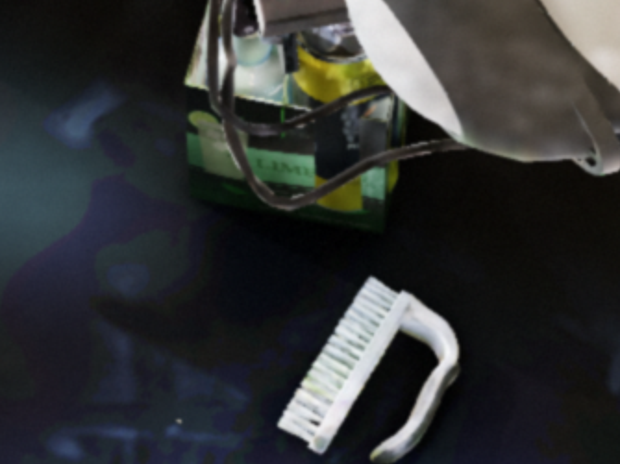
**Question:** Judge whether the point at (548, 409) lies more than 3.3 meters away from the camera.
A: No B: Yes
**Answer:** A

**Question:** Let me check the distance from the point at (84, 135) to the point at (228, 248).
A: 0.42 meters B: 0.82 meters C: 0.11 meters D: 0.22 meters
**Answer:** C

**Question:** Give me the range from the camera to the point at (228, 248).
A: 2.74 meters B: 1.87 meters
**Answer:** B

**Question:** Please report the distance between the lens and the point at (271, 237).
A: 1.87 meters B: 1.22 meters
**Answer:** A

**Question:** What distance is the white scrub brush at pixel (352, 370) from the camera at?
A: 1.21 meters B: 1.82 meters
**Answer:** B

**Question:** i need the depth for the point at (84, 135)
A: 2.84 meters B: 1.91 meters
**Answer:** B

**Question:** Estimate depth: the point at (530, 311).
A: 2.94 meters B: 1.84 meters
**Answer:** B

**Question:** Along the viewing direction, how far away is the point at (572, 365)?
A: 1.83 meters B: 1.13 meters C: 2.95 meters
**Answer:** A

